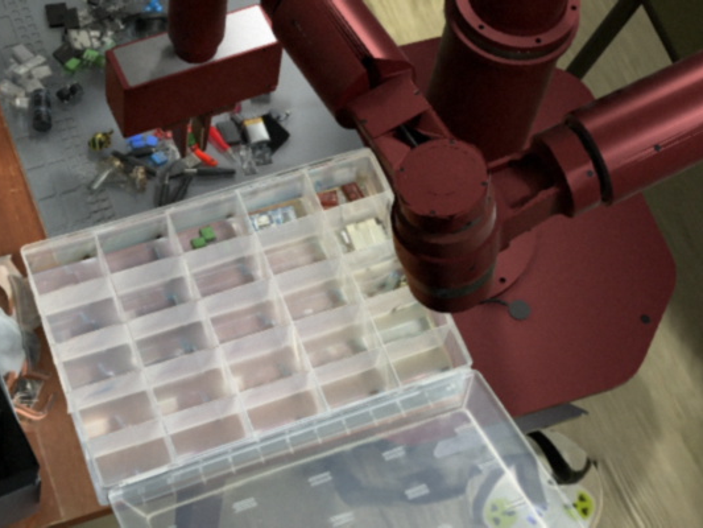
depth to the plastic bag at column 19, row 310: 1.48m.
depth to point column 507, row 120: 1.87m.
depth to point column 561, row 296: 2.17m.
